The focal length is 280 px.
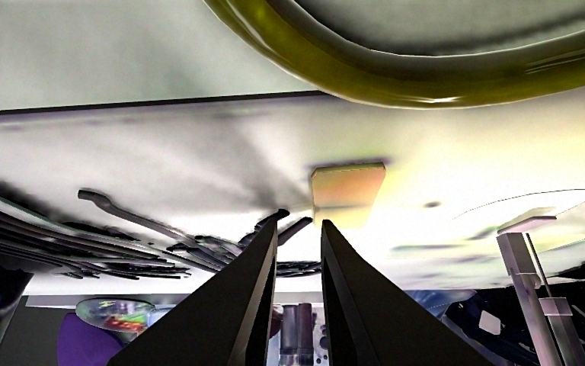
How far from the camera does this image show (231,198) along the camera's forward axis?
0.108 metres

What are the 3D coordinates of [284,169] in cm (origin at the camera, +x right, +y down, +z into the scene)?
(-0.2, -0.4, 8.8)

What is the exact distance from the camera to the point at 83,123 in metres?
0.067

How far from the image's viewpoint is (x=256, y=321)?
94 millimetres

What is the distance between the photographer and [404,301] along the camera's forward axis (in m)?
0.060

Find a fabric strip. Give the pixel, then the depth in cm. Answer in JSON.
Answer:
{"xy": [27, 215], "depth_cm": 10.5}

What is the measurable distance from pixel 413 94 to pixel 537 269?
1.026ft

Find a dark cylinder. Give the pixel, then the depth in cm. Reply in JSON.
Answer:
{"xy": [308, 357], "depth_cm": 64.6}

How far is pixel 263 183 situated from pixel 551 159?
87mm

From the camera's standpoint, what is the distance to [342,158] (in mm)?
82

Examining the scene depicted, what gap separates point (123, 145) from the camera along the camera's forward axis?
0.075 metres

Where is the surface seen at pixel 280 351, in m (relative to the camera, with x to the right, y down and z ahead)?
(-0.030, 0.431, 0.721)

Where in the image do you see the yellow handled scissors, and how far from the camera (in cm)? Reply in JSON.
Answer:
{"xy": [396, 85], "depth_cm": 4.5}

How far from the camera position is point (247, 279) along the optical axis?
0.068 meters

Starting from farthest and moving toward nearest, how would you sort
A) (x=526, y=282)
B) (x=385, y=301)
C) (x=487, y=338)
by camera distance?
(x=487, y=338)
(x=526, y=282)
(x=385, y=301)

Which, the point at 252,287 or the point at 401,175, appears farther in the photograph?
the point at 401,175

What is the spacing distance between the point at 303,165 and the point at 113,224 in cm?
10.6

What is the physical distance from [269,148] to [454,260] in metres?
0.208

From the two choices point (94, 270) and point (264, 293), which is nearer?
point (264, 293)

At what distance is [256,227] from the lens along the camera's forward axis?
0.135 meters
